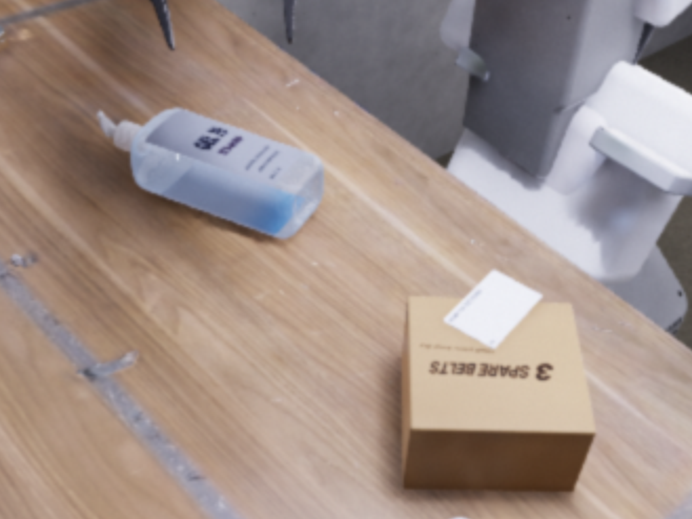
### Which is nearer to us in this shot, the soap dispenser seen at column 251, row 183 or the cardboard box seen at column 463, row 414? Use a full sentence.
Of the cardboard box seen at column 463, row 414 and the soap dispenser seen at column 251, row 183, the one nearer the lens is the cardboard box.

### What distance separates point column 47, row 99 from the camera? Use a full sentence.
Seen from the camera, point column 47, row 99 lies at a depth of 115.4 cm.

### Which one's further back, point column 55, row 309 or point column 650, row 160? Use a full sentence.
Comparing point column 650, row 160 and point column 55, row 309, the more distant object is point column 650, row 160.

